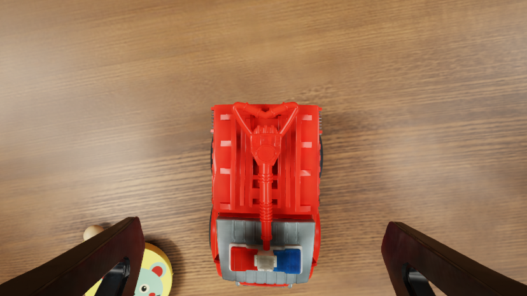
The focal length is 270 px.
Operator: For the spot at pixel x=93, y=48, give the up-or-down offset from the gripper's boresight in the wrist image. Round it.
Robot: 5 cm up
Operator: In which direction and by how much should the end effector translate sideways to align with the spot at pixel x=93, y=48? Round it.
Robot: 11 cm left
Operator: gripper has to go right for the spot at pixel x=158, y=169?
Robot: no
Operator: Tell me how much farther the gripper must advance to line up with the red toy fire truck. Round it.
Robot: 1 cm
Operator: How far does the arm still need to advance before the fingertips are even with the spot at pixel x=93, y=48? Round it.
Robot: 11 cm
